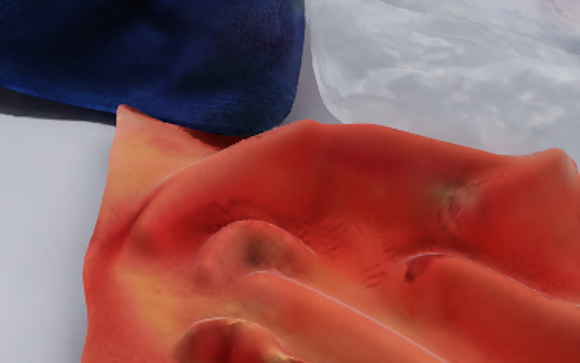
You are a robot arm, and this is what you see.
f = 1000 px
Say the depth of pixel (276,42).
0.361m.
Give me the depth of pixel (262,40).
0.363m.
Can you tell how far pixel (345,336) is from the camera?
0.277m.
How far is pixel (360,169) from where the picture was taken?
0.320m.
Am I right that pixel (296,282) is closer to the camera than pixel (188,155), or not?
Yes.
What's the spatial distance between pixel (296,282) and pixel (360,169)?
0.048m.
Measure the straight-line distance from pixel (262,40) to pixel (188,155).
0.053m.
